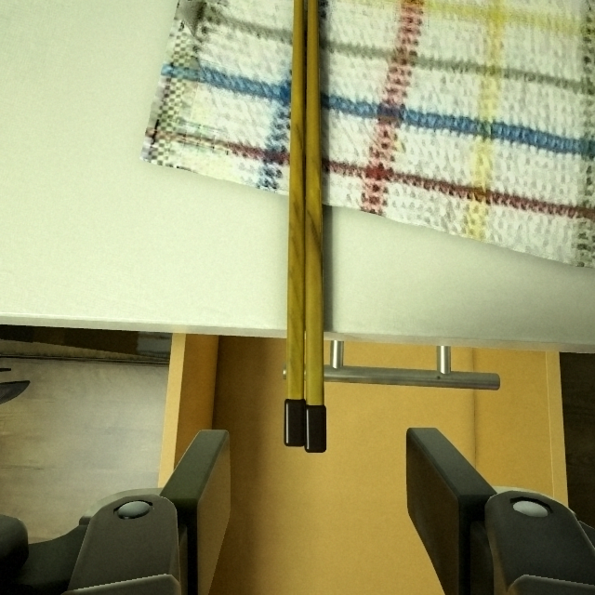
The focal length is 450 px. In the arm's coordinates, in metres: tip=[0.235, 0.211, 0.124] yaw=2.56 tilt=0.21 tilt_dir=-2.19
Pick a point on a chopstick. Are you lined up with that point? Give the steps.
Chopstick: pixel (315, 256)
Where the gripper would land: (309, 439)
Error right in the picture ≈ 0.003 m
Error up in the picture ≈ 0.070 m
Picture right, in the arm's axes = (cos(yaw), sin(yaw)) = (cos(2.56), sin(2.56)) = (-0.836, 0.549)
Picture up, in the arm's axes = (-sin(yaw), cos(yaw)) = (-0.549, -0.836)
Move = error right × picture right + error up × picture up = 0.003 × (-0.836, 0.549) + 0.070 × (-0.549, -0.836) = (-0.041, -0.057) m
Goal = tip + move = (0.235, 0.211) + (-0.041, -0.057) = (0.194, 0.154) m
Distance to move = √((-0.041)² + (-0.057)²) = 0.070 m
Lined up (within 0.02 m)? 0.070 ≥ 0.02, so no
